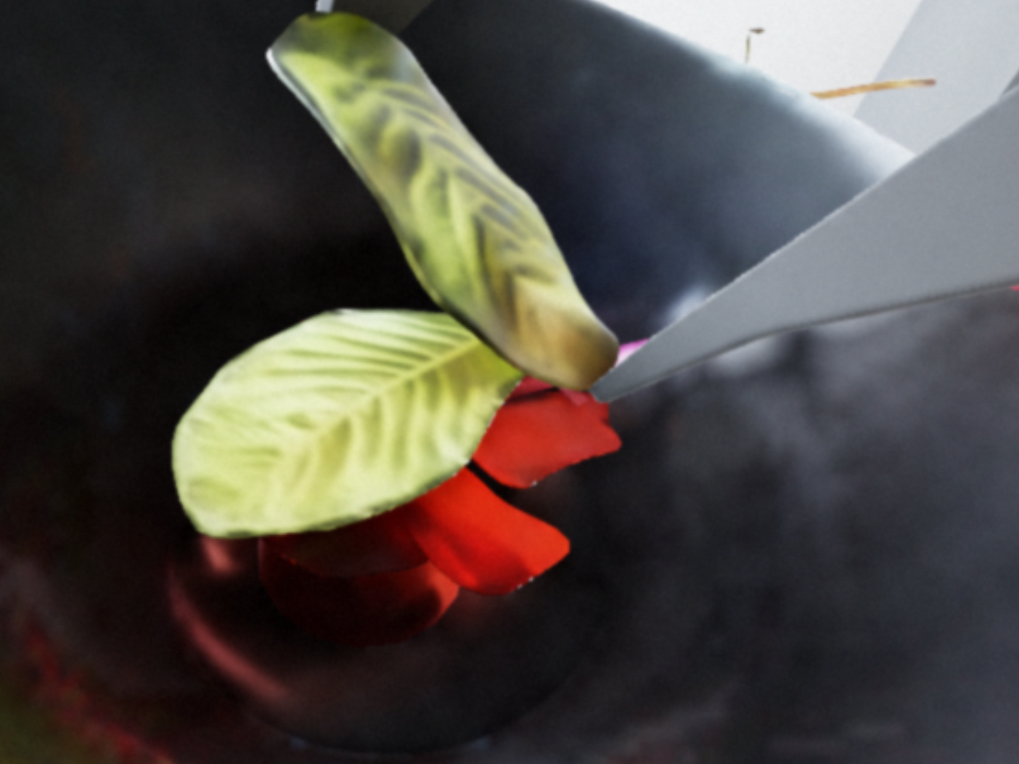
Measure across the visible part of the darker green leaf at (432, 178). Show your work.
Actual span ≈ 7.4 cm
Opposite edges: (317, 11), (580, 391)
Apparent span = √((580 - 317)² + (391 - 11)²) = 462 px
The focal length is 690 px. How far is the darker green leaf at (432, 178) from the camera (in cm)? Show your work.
Distance = focal length · actual span / apparent span = 690 · 7.4 / 462 = 11.1 cm
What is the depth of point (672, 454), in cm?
20.0
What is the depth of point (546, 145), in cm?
20.3
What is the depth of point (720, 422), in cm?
18.8
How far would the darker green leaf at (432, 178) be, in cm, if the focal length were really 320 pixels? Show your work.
Distance = focal length · actual span / apparent span = 320 · 7.4 / 462 = 5.1 cm
